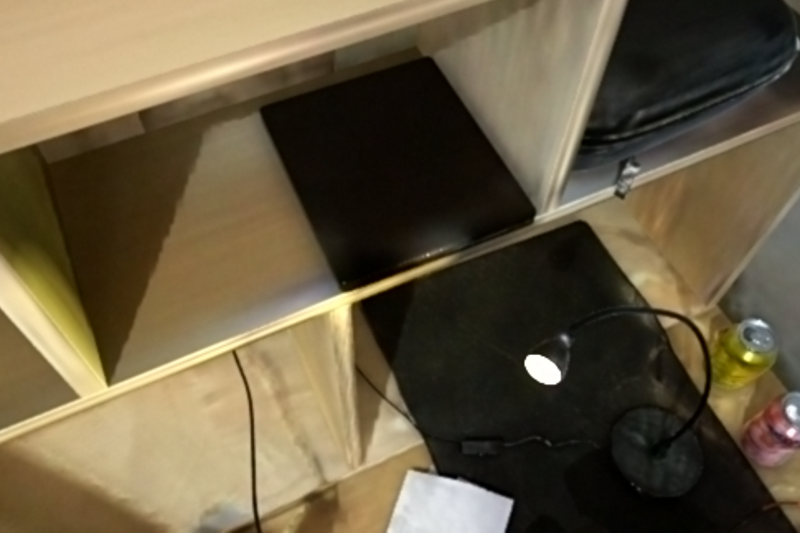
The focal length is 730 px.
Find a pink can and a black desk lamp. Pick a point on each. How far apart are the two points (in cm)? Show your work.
Pink can: pixel (782, 416), depth ≈ 91.4 cm
Black desk lamp: pixel (673, 454), depth ≈ 98.0 cm
Difference in the image plane ≈ 12.9 cm
Depth difference = 98.0 - 91.4 = 6.6 cm
Total distance = √(difference in the image plane² + depth difference²) = √(12.9² + 6.6²) = 14.5 cm
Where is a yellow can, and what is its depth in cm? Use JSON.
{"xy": [751, 349], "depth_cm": 96.6}
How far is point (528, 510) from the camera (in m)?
0.959
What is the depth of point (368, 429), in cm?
100.4
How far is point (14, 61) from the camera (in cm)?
34.6
